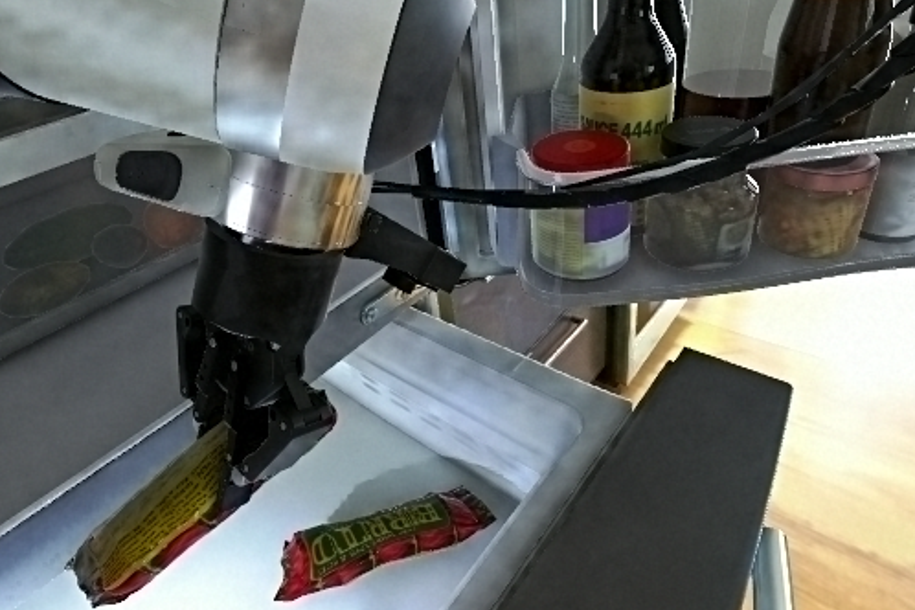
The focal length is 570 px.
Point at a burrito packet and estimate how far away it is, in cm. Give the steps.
Pixel: (392, 530)
Endpoints: (283, 570), (490, 509)
Size in the image = sqrt((490 - 283)^2 + (570 - 509)^2) = 216 px
True size: about 17.5 cm
Depth = focal length * true size / size in the image = 570 * 17.5 / 216 = 46.2 cm
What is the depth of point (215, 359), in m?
0.325
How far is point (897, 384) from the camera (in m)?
1.410
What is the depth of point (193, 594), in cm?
49.2
